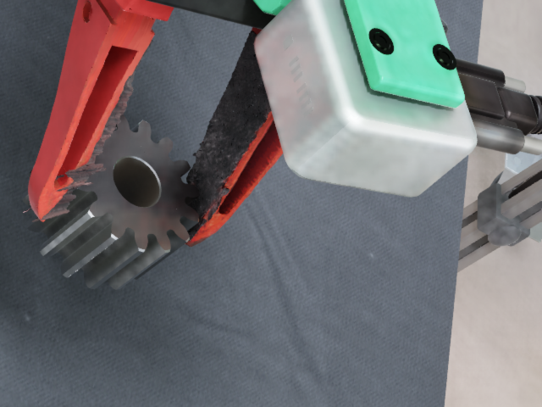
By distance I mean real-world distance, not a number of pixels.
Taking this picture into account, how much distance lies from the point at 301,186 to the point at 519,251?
61.30 inches

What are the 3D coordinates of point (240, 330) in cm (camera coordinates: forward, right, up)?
(65.5, -1.0, -4.2)

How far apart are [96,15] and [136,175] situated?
65mm

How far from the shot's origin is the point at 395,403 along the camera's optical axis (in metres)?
0.68

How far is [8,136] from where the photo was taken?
631 millimetres

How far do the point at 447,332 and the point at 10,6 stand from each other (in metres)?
0.20

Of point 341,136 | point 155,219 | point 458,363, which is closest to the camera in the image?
point 341,136

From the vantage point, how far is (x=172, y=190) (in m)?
0.55

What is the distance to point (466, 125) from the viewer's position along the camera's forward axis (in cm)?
46.2

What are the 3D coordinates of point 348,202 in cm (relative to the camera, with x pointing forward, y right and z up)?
(71.6, 2.8, 0.0)

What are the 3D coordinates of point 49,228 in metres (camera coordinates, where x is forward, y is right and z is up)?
(0.543, -0.060, -0.007)

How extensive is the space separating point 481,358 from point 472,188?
0.22m

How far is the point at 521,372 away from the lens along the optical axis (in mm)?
2146

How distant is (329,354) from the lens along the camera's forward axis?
67.5 centimetres

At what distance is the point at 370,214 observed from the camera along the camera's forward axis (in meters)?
0.72

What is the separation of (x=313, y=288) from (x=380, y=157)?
0.772 ft

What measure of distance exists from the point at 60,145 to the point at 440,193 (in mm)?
265

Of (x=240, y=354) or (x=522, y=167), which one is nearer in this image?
(x=240, y=354)

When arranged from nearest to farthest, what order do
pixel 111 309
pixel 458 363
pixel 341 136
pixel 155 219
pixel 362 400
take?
pixel 341 136 < pixel 155 219 < pixel 111 309 < pixel 362 400 < pixel 458 363

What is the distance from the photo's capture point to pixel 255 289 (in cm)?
66.7

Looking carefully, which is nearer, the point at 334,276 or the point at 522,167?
the point at 334,276

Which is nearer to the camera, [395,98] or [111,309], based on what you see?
[395,98]

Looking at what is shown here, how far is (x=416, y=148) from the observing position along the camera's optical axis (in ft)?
1.49
